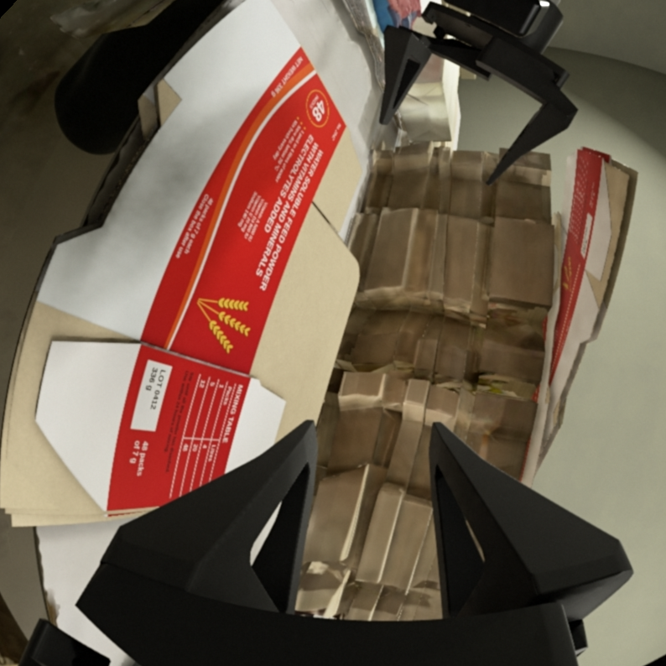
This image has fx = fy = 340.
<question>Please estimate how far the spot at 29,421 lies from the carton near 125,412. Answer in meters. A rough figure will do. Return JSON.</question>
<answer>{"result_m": 0.05}</answer>
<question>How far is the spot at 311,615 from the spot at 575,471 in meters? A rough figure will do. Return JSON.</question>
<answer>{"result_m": 1.28}</answer>
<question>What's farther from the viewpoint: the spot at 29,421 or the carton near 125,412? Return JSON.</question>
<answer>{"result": "carton near 125,412"}</answer>
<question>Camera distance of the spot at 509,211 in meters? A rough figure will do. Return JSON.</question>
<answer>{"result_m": 0.36}</answer>
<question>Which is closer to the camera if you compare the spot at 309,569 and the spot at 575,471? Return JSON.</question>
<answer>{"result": "spot at 309,569"}</answer>
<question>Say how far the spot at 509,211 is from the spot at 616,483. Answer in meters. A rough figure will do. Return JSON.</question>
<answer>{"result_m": 1.39}</answer>
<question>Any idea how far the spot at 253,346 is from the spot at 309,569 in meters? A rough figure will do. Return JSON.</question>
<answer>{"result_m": 0.30}</answer>
